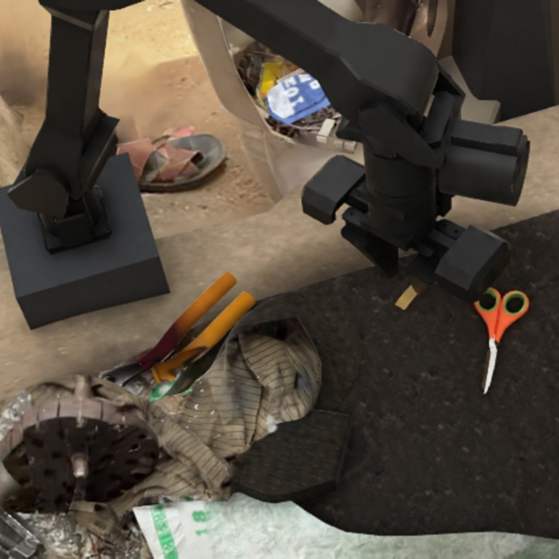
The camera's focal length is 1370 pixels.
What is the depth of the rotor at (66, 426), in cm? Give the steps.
Physical size ≈ 11.5 cm
Edges: (11, 476), (114, 383)
Size in the image = sqrt((114 - 11)^2 + (476 - 383)^2) = 139 px
Depth = focal length * physical size / size in the image = 1370 * 11.5 / 139 = 113.3 cm
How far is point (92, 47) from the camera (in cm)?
109.4
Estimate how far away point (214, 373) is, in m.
1.19
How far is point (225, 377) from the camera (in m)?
1.17
